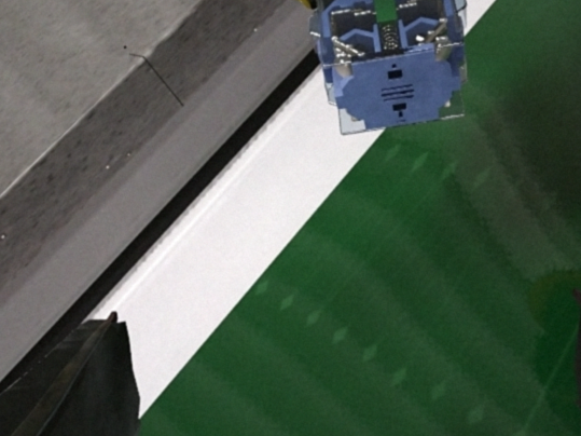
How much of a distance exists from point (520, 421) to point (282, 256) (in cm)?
11.5

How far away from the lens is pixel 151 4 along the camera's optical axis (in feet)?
1.49

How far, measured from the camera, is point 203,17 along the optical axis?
0.42 m

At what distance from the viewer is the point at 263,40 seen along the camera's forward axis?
1.557 feet

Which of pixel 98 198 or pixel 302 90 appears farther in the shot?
pixel 302 90

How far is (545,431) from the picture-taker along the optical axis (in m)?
0.18

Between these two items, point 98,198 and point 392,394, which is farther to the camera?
point 98,198

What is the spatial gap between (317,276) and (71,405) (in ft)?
0.54

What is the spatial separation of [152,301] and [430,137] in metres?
0.21

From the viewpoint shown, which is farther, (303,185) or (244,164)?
(244,164)

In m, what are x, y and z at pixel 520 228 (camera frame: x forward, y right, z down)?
(0.226, 0.073, 0.003)

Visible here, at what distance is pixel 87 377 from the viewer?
10.6 centimetres

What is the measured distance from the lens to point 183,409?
250 mm

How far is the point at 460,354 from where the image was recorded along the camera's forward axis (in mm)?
208

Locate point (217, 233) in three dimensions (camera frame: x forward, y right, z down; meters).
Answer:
(0.428, -0.043, 0.009)

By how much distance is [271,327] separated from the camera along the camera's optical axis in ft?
0.83

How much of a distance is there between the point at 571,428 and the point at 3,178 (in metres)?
0.32

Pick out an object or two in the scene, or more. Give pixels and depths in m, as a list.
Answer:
- push button [417,50]: 0.151 m
